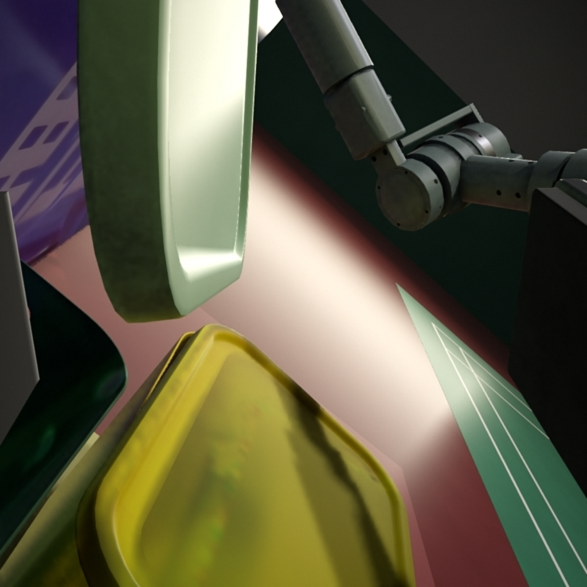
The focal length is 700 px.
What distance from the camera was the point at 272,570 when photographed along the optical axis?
0.385 metres

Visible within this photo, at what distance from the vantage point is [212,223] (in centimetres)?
25.8

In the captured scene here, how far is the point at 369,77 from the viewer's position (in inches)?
24.95

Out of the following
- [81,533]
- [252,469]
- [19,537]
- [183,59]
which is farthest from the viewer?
[19,537]

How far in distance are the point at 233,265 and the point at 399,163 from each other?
1.190 feet

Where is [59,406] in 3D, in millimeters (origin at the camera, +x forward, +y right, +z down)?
(466, -156, 75)

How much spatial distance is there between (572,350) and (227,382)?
1.467 feet

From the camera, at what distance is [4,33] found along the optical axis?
0.777m

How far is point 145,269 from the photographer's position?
0.128 metres

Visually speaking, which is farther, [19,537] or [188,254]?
[19,537]

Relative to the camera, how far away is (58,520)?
375mm

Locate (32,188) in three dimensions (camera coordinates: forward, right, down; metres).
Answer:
(1.450, -0.543, -0.218)

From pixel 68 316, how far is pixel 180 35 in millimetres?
337

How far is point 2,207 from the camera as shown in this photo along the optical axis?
88 mm

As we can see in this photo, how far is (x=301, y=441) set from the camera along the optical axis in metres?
0.535

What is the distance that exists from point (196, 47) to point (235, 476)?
30.0 cm

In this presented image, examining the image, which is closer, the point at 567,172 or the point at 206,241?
the point at 206,241
